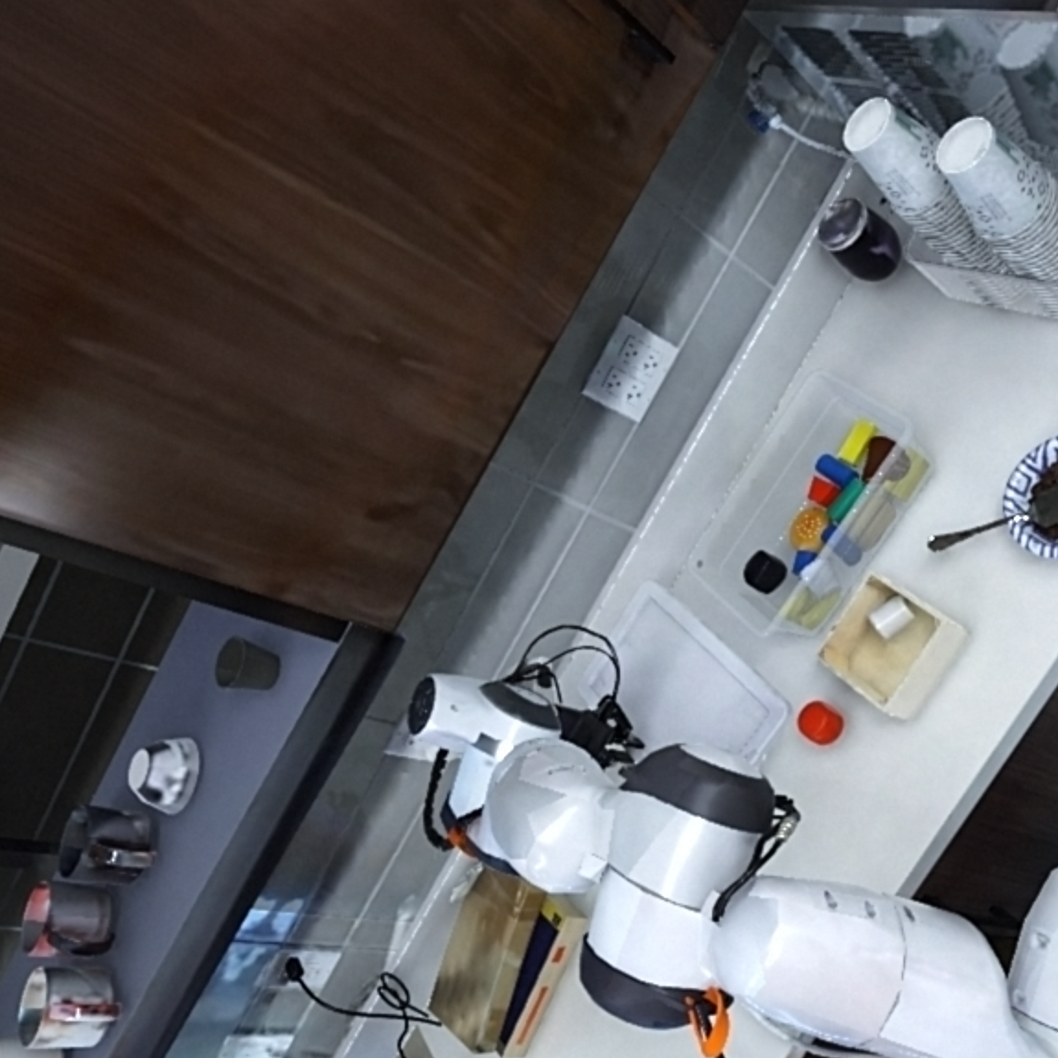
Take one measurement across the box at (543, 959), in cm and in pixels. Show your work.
True size ≈ 25.6 cm
Edges: (500, 1056), (570, 901)
Size in the image = √((570 − 500)² + (1056 − 901)²) = 170 px
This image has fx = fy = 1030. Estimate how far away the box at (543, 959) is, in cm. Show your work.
Depth = focal length × true size / size in the image = 1030 × 25.6 / 170 = 155.1 cm
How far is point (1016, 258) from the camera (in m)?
1.156
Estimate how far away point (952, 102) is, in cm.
111.1
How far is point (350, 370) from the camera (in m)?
0.866
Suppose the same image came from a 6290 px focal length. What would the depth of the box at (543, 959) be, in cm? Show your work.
Depth = focal length × true size / size in the image = 6290 × 25.6 / 170 = 947.2 cm
